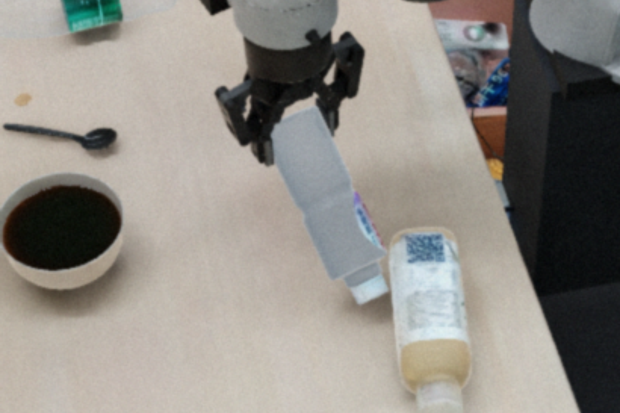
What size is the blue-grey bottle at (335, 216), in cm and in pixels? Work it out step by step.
Physical size ≈ 16.2 cm
Edges: (287, 116), (366, 281)
Apparent size = √((366 - 287)² + (281 - 116)²) = 183 px
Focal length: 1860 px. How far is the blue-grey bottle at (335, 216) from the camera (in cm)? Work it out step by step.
Distance = focal length × physical size / apparent size = 1860 × 16.2 / 183 = 164.7 cm
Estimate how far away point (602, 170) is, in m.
1.974
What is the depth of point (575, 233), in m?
2.051
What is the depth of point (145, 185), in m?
1.782
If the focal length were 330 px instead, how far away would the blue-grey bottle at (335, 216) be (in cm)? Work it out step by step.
Distance = focal length × physical size / apparent size = 330 × 16.2 / 183 = 29.2 cm
